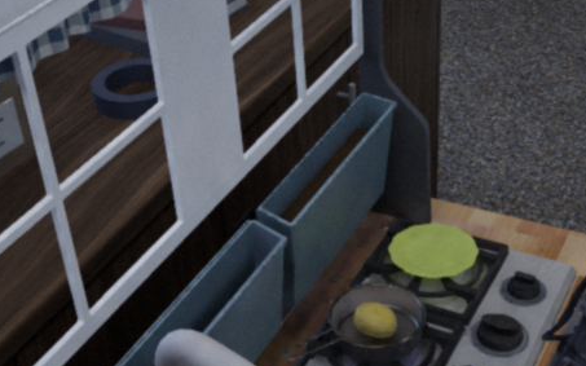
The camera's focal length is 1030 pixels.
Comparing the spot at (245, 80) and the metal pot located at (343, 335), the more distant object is the spot at (245, 80).
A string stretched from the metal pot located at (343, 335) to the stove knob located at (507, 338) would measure 6.5 in.
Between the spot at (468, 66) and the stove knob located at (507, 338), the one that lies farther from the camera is the spot at (468, 66).
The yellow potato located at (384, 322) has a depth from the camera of 39.6 in.
